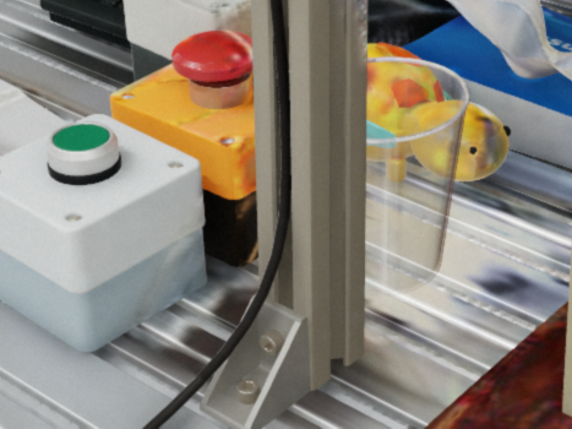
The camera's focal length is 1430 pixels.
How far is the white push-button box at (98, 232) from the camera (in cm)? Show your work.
Physical span ~ 8.8 cm
Opposite edges: (51, 133), (141, 323)
Apparent span = sqrt((141 - 51)**2 + (323 - 133)**2) = 210 px
Distance from the camera = focal length * physical span / apparent span = 1430 * 8.8 / 210 = 59.9 cm
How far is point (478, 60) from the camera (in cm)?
73.8
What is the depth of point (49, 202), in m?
0.58
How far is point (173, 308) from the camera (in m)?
0.63
